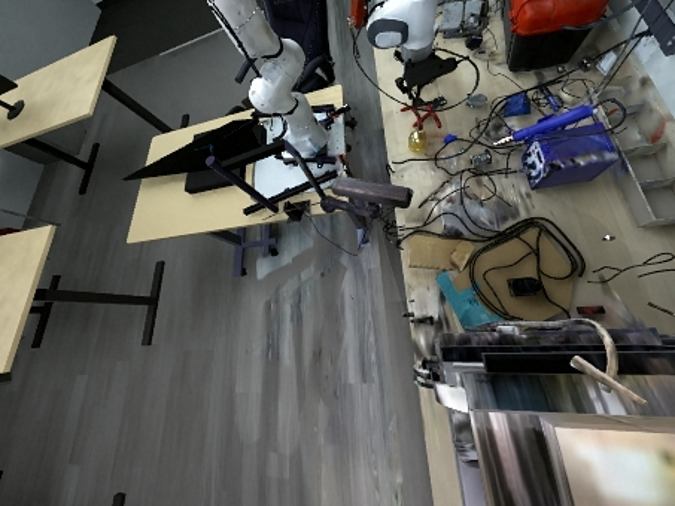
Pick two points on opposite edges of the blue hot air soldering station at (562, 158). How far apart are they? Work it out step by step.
Physical size: about 14.4 cm
Edge pixels: (559, 137), (567, 184)
Size in pixels = sqrt((567 - 559)^2 + (184 - 137)^2) = 48 px
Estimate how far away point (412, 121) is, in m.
1.037
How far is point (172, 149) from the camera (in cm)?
152.2
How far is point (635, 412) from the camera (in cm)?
36.3
